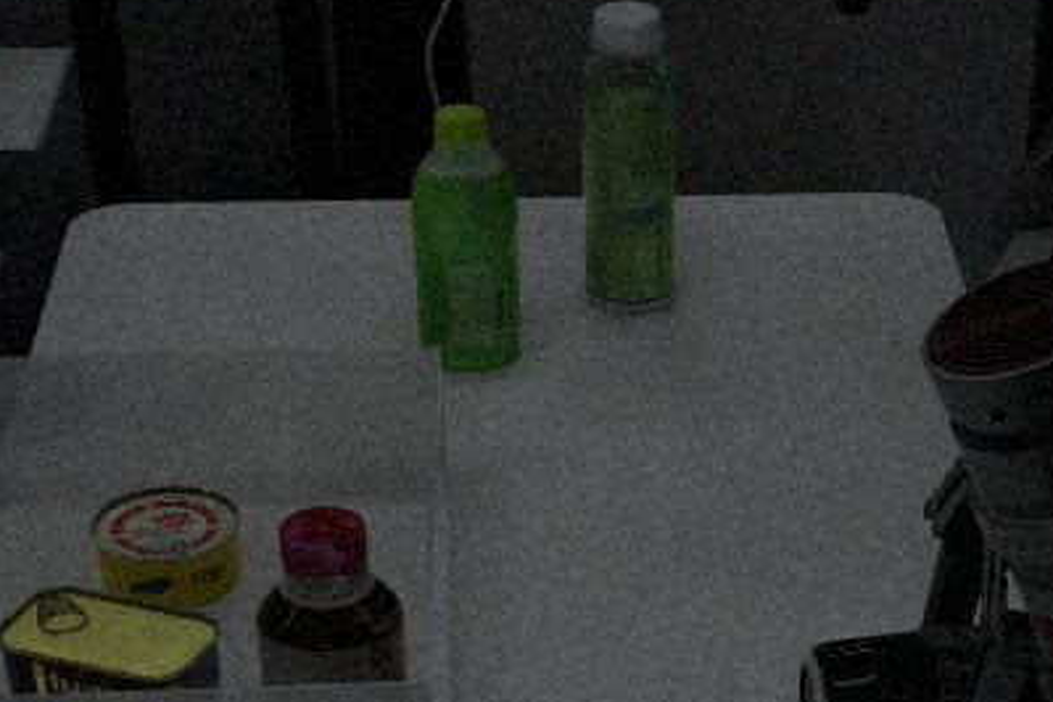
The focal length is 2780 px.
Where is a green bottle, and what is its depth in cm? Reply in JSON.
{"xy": [457, 201], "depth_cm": 158.3}
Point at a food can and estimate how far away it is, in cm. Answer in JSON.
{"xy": [188, 563], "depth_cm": 140.2}
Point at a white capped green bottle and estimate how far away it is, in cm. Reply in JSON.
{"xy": [639, 257], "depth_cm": 169.8}
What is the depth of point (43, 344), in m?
1.668
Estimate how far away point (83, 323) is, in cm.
169.2
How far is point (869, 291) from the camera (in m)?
1.756
